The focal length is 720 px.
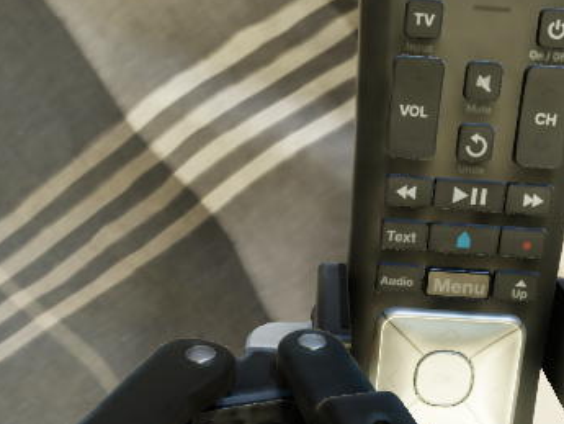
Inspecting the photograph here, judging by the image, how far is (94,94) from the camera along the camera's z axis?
229mm

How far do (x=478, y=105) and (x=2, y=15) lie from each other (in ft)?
0.512

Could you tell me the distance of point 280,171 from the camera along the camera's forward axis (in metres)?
0.223

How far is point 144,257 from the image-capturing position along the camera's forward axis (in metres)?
0.249

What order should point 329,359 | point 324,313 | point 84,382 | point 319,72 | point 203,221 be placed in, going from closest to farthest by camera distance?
point 329,359 → point 324,313 → point 319,72 → point 203,221 → point 84,382

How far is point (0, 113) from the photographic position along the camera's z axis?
23.8 centimetres

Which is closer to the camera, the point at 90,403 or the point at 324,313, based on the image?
the point at 324,313

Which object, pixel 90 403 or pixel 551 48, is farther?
pixel 90 403

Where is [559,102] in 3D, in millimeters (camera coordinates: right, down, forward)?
(56, -22, 144)

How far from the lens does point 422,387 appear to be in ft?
0.531

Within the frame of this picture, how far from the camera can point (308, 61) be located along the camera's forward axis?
21.5 cm

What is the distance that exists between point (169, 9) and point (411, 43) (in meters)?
0.094

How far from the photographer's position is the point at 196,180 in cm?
23.0

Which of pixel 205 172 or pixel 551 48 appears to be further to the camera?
pixel 205 172

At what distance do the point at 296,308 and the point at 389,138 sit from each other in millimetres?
91

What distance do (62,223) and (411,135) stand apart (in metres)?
0.142

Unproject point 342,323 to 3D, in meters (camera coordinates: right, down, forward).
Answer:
(0.011, 0.021, 0.136)

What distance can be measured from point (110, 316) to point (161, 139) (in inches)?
2.86

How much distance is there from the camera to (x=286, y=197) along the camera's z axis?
22.5 cm

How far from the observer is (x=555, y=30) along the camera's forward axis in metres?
0.141

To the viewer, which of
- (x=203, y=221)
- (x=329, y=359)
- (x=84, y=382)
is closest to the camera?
(x=329, y=359)

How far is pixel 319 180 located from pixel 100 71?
0.076 metres

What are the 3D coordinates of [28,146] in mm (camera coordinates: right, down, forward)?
(-82, -21, 238)
